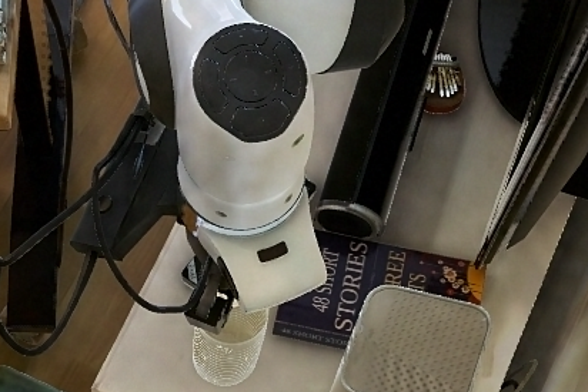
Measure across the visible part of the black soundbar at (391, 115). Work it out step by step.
Real size ≈ 7.3 cm
Opposite edges: (349, 102), (419, 125)
Size in the image = √((419 - 349)² + (125 - 102)²) = 74 px
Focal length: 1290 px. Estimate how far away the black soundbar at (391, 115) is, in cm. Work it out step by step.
Depth = focal length × real size / size in the image = 1290 × 7.3 / 74 = 127.3 cm
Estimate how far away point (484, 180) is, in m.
1.322
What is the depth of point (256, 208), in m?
0.847
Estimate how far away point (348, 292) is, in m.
1.252
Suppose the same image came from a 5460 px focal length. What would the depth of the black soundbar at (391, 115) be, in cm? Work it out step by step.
Depth = focal length × real size / size in the image = 5460 × 7.3 / 74 = 538.6 cm
